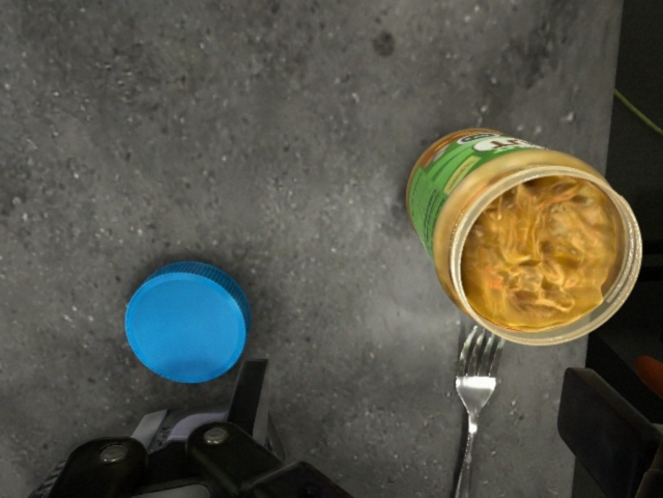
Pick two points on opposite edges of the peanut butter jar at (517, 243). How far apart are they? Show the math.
Actual size ≈ 7.2 cm
Endpoints: (490, 330), (548, 149)
Apparent size = √((548 − 490)² + (330 − 149)²) = 190 px
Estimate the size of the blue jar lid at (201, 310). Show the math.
Actual size ≈ 7.4 cm
Endpoints: (146, 366), (233, 279)
Apparent size = √((233 − 146)² + (366 − 279)²) = 123 px
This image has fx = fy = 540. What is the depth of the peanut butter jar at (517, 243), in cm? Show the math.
Distance from the camera = focal length × actual size / apparent size = 540 × 7.2 / 190 = 20.5 cm
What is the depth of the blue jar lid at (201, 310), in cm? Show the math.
Distance from the camera = focal length × actual size / apparent size = 540 × 7.4 / 123 = 32.5 cm
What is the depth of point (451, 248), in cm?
20.2
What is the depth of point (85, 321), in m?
0.336
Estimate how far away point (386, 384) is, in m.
0.347
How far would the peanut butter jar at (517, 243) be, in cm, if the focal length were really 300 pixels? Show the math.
Distance from the camera = focal length × actual size / apparent size = 300 × 7.2 / 190 = 11.4 cm
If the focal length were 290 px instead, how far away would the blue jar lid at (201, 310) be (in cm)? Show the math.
Distance from the camera = focal length × actual size / apparent size = 290 × 7.4 / 123 = 17.4 cm
